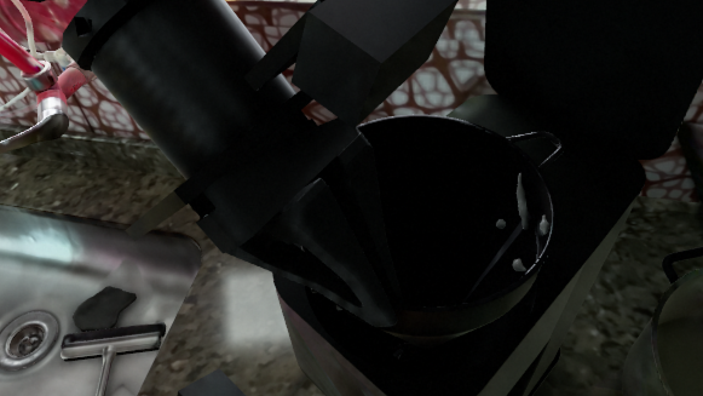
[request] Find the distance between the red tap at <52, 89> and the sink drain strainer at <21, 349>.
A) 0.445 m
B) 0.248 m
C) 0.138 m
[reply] A)
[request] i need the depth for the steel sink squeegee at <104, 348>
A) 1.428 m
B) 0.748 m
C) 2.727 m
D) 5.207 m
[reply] B)
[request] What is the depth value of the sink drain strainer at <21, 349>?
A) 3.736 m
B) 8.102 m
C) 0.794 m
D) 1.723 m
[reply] C)
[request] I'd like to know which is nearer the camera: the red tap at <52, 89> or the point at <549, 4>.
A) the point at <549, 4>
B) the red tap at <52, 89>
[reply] A)
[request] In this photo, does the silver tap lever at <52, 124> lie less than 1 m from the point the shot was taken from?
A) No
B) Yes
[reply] B)
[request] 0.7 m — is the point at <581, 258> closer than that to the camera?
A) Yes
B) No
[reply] A)
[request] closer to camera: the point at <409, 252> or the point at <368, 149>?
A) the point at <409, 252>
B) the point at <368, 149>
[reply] B)
